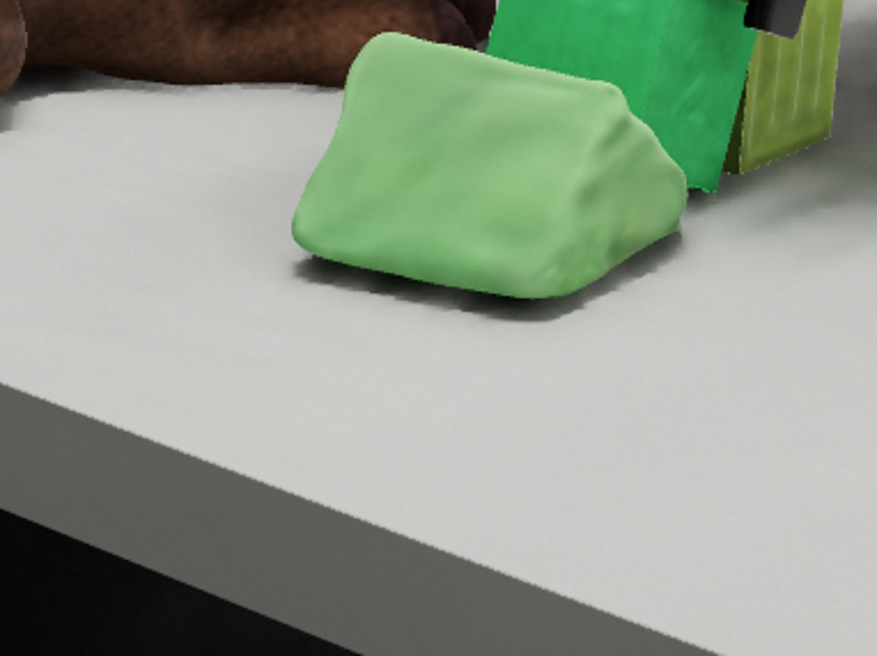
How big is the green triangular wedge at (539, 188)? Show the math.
Physical size ≈ 10.0 cm
Edge pixels: (333, 138), (679, 222)
Apparent size = sqrt((679 - 333)^2 + (222 - 138)^2) = 356 px
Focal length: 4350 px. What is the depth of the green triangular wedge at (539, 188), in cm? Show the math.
Depth = focal length * physical size / apparent size = 4350 * 10.0 / 356 = 122.2 cm
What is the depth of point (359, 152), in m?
1.165
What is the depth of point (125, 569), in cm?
240.9
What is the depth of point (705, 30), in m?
1.219
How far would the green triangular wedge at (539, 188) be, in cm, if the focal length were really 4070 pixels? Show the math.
Depth = focal length * physical size / apparent size = 4070 * 10.0 / 356 = 114.3 cm
